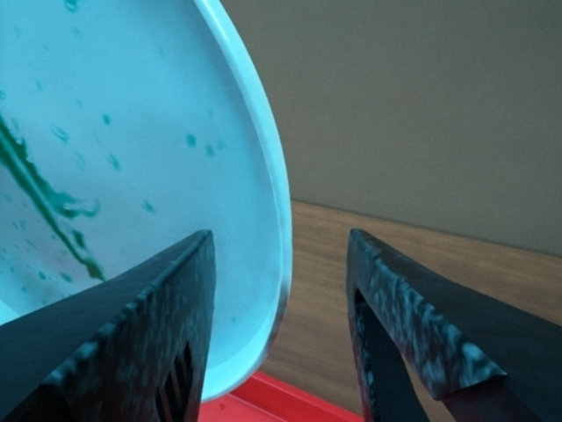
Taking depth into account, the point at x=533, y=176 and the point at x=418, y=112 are 13 centimetres apart.
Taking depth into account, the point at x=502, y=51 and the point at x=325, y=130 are 18 centimetres apart.
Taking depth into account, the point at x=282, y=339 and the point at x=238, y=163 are 26 centimetres apart.
